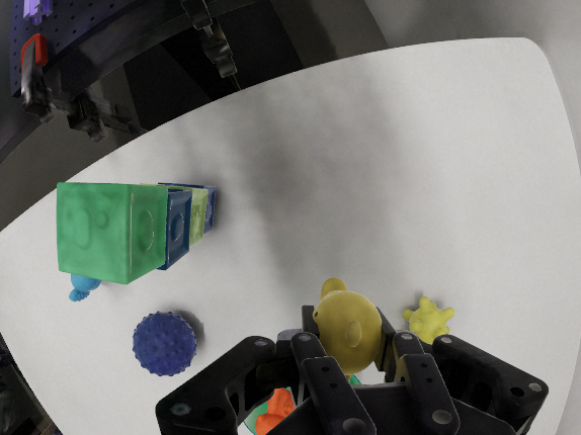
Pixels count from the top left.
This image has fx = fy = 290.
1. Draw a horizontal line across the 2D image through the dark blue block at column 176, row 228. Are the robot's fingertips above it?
no
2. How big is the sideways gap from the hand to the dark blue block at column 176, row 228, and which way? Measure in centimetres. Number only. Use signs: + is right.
-11.4
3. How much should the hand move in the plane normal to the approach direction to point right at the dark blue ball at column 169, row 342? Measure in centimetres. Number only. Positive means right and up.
(-16.5, -9.3)
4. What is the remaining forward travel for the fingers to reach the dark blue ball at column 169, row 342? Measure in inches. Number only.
4.7
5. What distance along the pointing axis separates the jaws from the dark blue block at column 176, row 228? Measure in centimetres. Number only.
5.1
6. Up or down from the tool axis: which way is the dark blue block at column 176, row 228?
up
